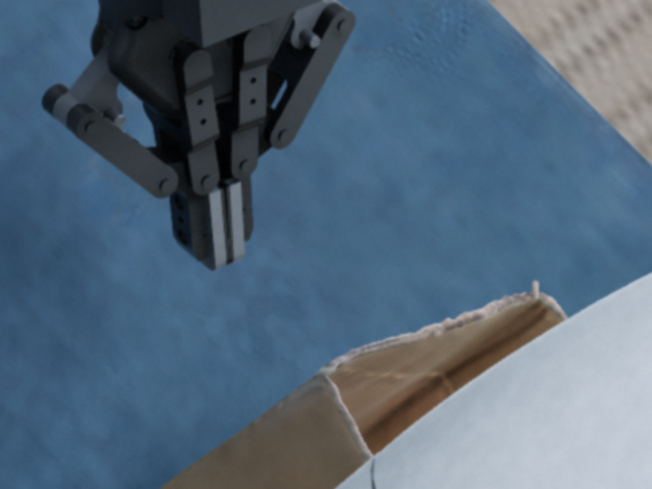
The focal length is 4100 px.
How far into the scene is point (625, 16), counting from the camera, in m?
2.35

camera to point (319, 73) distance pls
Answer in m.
1.54

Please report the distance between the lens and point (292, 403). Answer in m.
1.50

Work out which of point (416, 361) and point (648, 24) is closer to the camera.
point (416, 361)

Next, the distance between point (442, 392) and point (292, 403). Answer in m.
0.14

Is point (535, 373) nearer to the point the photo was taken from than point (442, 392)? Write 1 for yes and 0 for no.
1

